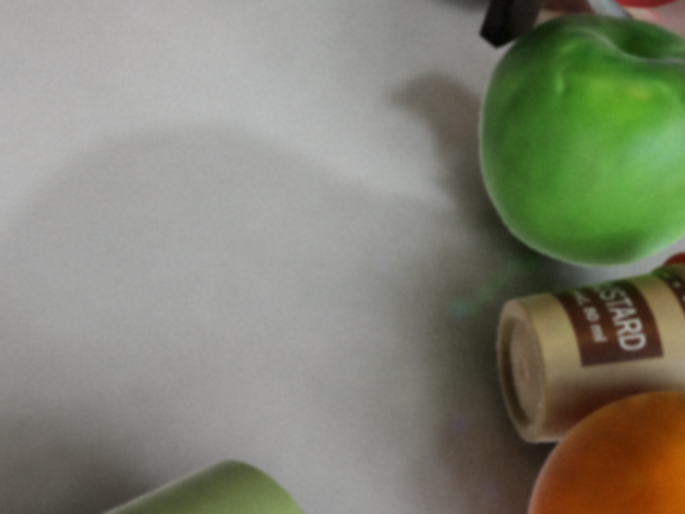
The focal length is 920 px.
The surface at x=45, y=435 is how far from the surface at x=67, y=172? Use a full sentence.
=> In the real scene, the surface at x=67, y=172 and the surface at x=45, y=435 are separated by 85 mm, point to point.
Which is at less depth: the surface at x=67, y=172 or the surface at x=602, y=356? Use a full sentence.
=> Of the surface at x=602, y=356 and the surface at x=67, y=172, the one nearer the lens is the surface at x=602, y=356.
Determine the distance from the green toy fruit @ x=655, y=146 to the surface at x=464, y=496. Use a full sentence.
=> The surface at x=464, y=496 lies at a distance from the green toy fruit @ x=655, y=146 of about 104 mm.
